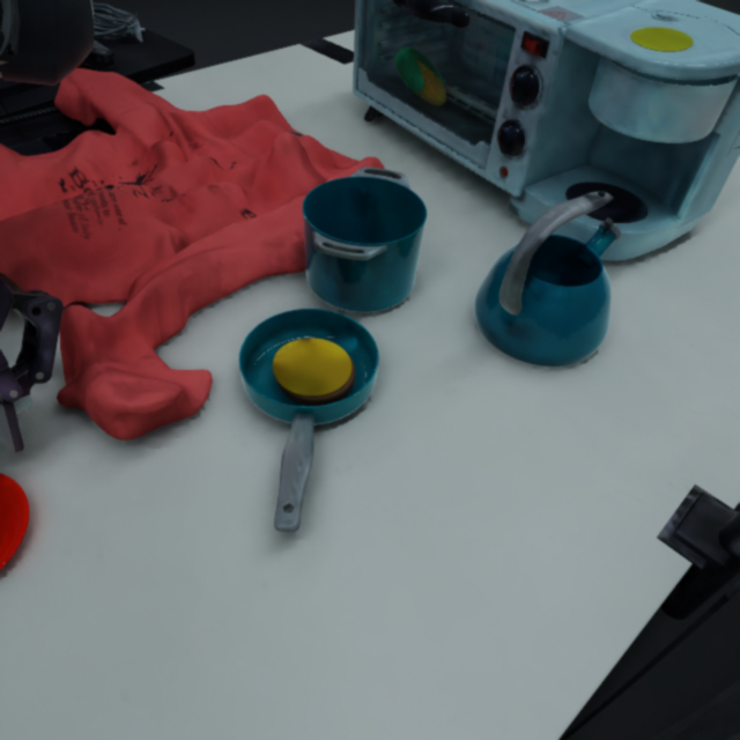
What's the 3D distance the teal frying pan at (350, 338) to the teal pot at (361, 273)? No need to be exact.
Around 6 cm

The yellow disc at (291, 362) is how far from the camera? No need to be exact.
Around 51 cm

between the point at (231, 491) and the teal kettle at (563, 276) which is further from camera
The teal kettle at (563, 276)

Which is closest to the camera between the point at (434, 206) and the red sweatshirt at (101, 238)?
The red sweatshirt at (101, 238)

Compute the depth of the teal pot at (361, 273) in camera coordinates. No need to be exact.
Around 54 cm

